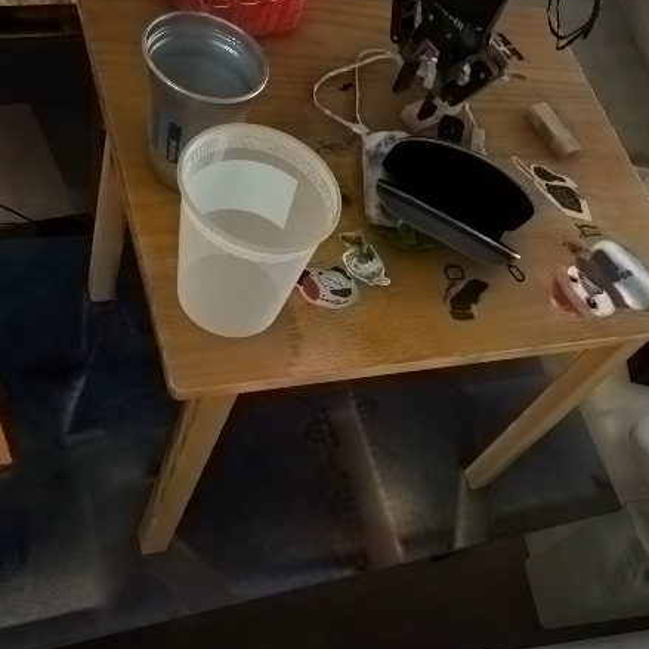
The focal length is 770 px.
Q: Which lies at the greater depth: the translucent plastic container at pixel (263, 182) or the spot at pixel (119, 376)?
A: The spot at pixel (119, 376).
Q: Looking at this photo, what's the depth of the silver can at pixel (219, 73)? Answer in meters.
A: 0.71 m.
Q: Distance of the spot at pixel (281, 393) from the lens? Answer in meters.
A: 1.26 m.
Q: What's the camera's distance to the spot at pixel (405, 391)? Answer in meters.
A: 1.33 m.
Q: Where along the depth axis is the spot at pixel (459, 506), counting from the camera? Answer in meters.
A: 1.24 m.
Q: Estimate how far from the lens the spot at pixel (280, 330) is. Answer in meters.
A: 0.68 m.
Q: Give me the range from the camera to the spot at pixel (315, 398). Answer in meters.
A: 1.28 m.
